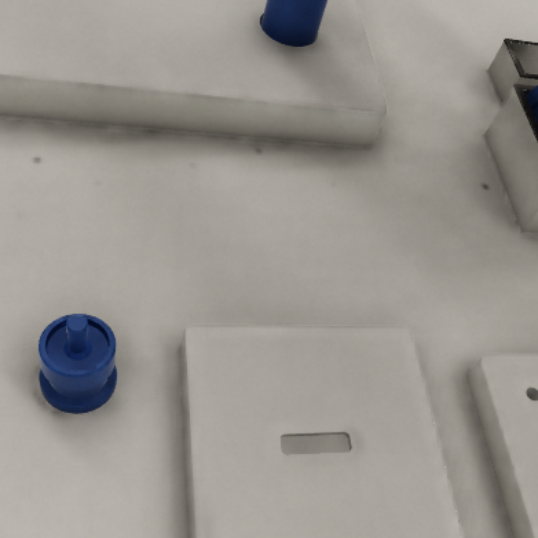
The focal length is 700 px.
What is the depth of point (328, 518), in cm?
12.9
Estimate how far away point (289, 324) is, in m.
0.16
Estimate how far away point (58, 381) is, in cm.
12.7
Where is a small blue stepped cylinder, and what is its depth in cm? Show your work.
Pixel: (68, 340)
Edge pixels: (39, 363), (115, 363)
Size in the image = 115 - 39 = 76 px
Actual size: about 1.3 cm
Distance = focal length * actual size / size in the image = 700 * 1.3 / 76 = 12.0 cm
